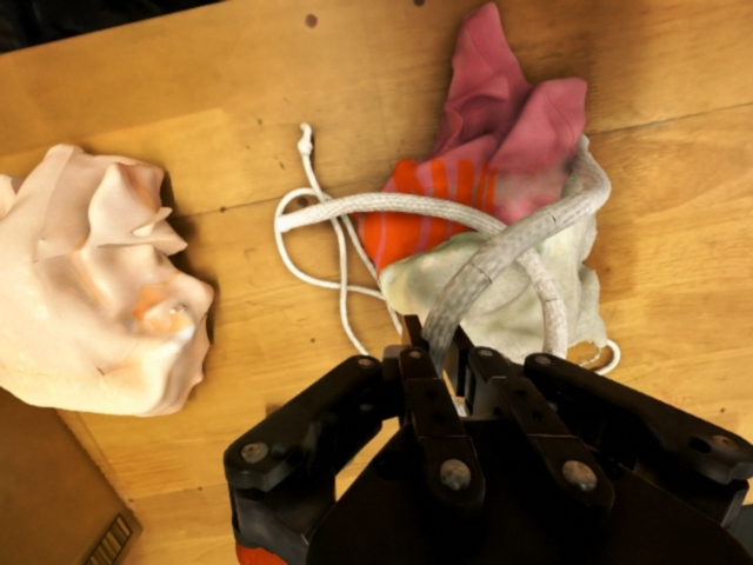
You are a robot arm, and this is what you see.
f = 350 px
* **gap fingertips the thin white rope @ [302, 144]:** 182 mm
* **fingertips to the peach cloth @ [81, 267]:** 236 mm
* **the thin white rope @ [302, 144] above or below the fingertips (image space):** above
